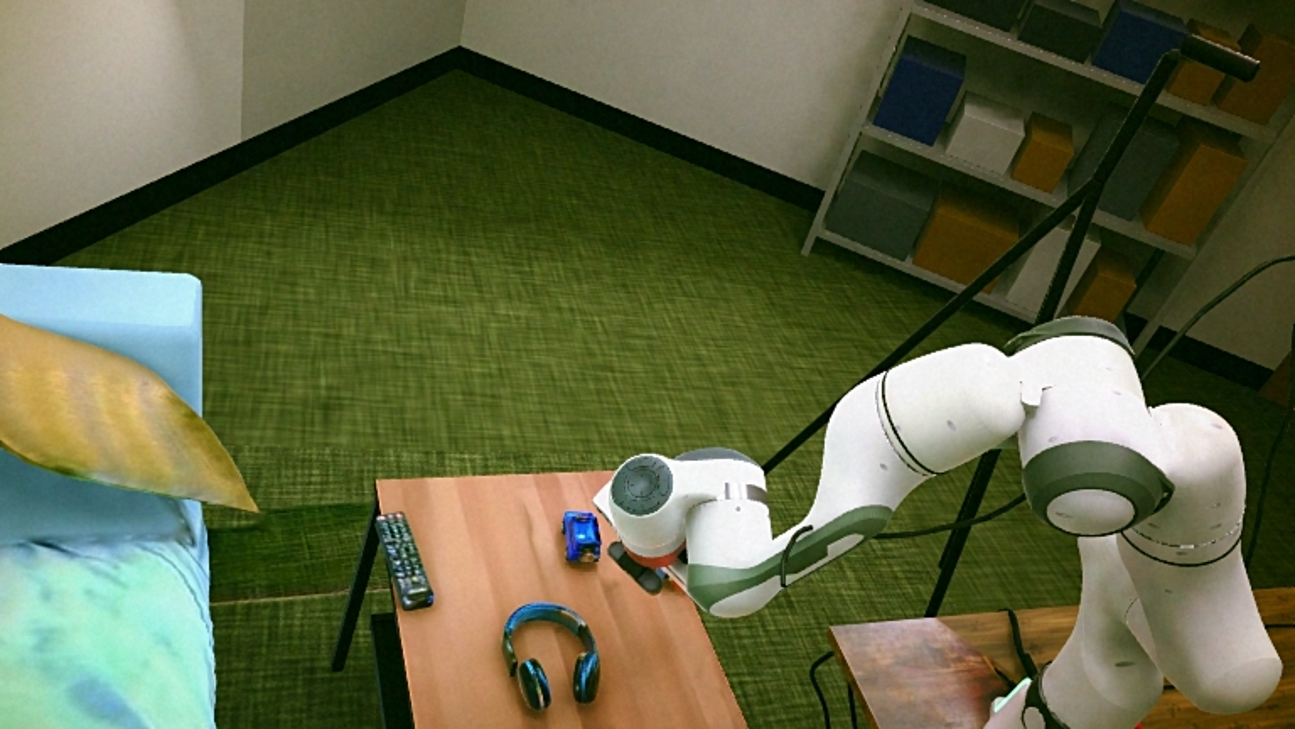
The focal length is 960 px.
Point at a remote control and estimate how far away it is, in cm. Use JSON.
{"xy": [400, 535], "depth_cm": 141.9}
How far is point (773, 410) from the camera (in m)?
2.765
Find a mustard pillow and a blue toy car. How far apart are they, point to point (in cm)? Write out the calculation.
Mustard pillow: at (51, 373), depth ~ 127.3 cm
Blue toy car: at (585, 527), depth ~ 148.7 cm
Difference across the image ~ 73.2 cm
Depth difference = 148.7 - 127.3 = 21.4 cm
Total distance = sqrt(difference across the image**2 + depth difference**2) = sqrt(73.2**2 + 21.4**2) = 76.3 cm
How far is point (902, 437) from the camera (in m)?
0.886
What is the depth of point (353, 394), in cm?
235.4
